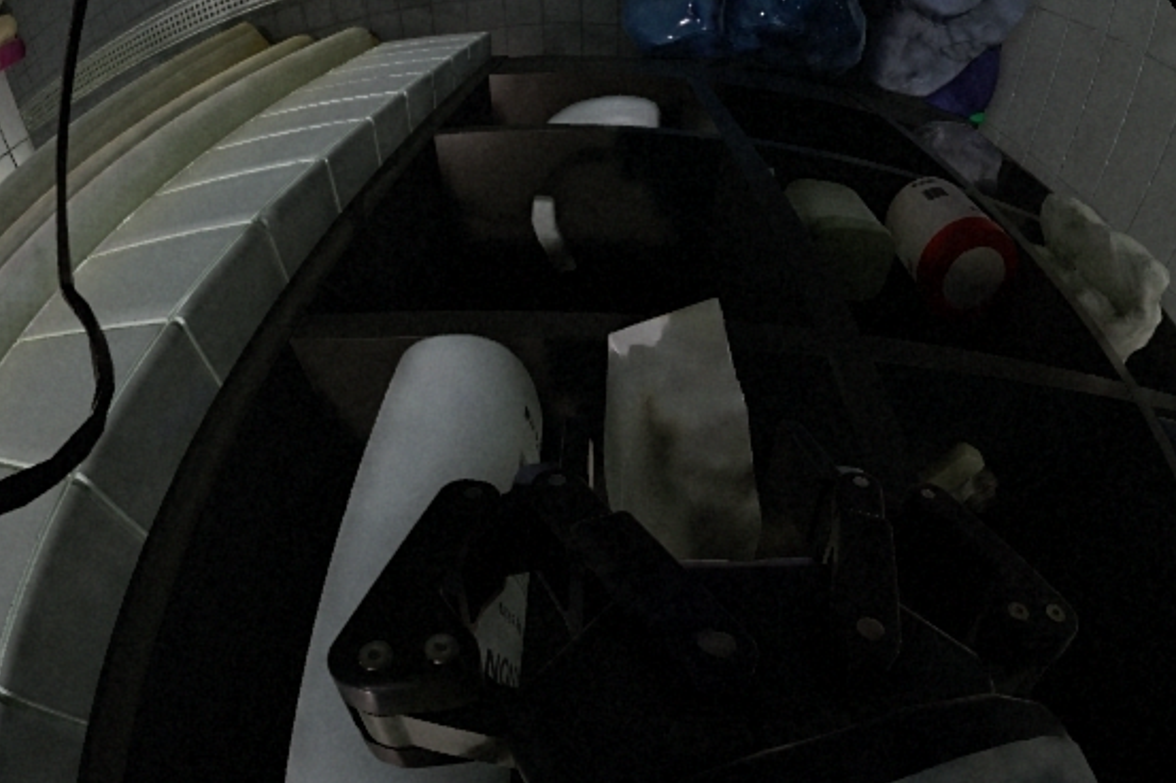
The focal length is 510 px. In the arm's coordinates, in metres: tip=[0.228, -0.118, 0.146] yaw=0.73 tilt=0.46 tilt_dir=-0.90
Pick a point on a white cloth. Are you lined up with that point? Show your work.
White cloth: at (1094, 260)
Going straight down, the gripper lands at: (671, 338)
Offset right in the picture ≈ 0.363 m
Offset up in the picture ≈ 0.028 m
Picture right, in the arm's axes = (cos(yaw), sin(yaw)) = (cos(0.73), sin(0.73)) = (0.745, 0.667)
Picture up, in the arm's axes = (-sin(yaw), cos(yaw)) = (-0.667, 0.745)
Move = offset right · picture right + offset up · picture up = 0.363 · (0.745, 0.667) + 0.028 · (-0.667, 0.745) = (0.252, 0.263) m
Goal = tip + move = (0.228, -0.118) + (0.252, 0.263) = (0.480, 0.145) m
Distance to move = √(0.252² + 0.263²) = 0.364 m
Lined up (within 0.02 m)? 0.364 ≥ 0.02, so no
